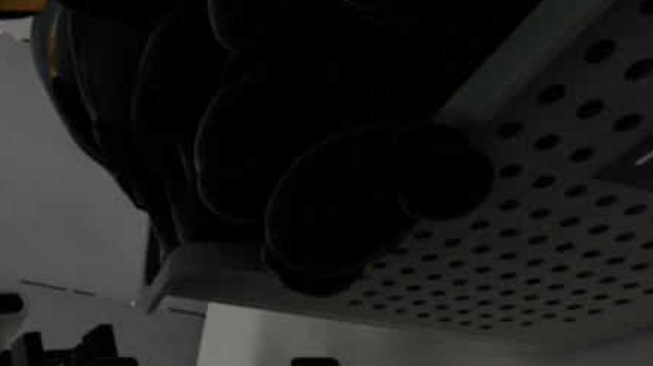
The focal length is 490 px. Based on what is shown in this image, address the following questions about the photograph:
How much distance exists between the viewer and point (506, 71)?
0.317 feet

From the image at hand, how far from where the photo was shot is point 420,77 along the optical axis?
113 millimetres

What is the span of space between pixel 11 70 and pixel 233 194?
0.85 meters

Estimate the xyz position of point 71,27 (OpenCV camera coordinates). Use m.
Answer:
(-0.080, -0.049, 0.147)

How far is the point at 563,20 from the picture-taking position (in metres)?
0.09

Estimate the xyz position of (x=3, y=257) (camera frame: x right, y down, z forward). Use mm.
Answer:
(-522, 118, 709)

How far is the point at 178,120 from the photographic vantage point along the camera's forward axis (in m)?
0.14

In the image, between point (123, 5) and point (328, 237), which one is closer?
point (328, 237)

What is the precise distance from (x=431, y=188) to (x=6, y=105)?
864mm

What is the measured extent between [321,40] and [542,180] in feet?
0.21

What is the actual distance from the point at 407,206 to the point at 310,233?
0.068 feet

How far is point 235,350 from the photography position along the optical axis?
64.4cm

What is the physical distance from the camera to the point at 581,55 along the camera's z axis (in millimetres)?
103

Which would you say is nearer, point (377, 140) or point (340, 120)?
point (377, 140)

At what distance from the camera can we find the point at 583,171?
13.0cm

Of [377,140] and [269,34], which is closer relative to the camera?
[377,140]

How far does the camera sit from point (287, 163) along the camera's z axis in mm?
114

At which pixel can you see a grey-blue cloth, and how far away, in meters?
(83, 91), 0.149 meters
